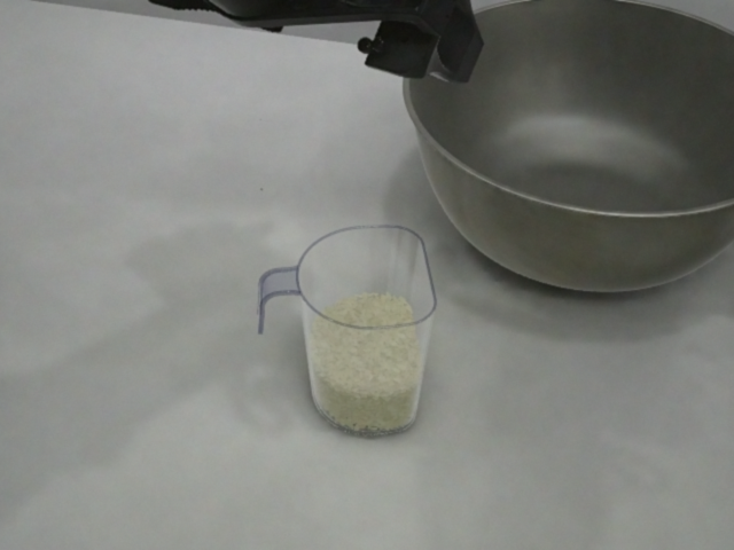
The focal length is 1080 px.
Could you figure out which of the spot at pixel (x=193, y=237) and the clear container at (x=382, y=384) is farther away?
The spot at pixel (x=193, y=237).
depth check: the spot at pixel (x=73, y=97) vs the spot at pixel (x=36, y=237), which is farther
The spot at pixel (x=73, y=97).
how far is the spot at pixel (x=687, y=26) from the clear container at (x=382, y=384) in real life
Report lengths in millimeters.
315 millimetres.
So which is further, the spot at pixel (x=130, y=425) or the spot at pixel (x=350, y=213)?
The spot at pixel (x=350, y=213).
